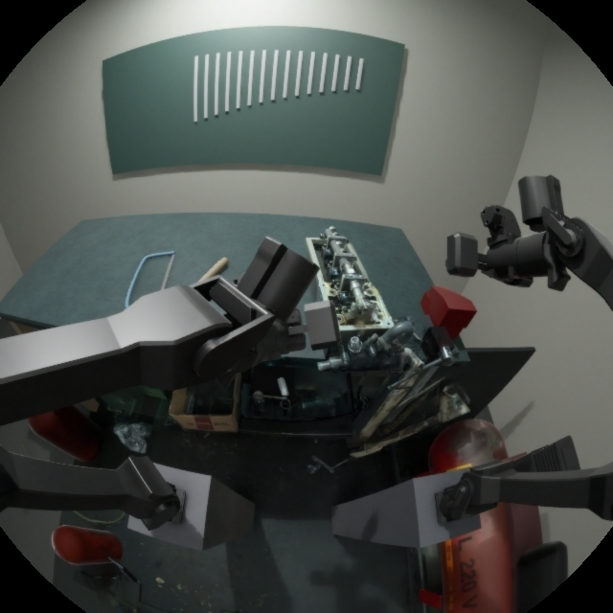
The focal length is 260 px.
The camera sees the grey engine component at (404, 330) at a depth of forty-eight centimetres.
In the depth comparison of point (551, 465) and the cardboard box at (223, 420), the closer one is point (551, 465).
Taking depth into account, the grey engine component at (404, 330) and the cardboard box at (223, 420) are seventy-nine centimetres apart.
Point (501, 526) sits forty-seven centimetres from the camera.
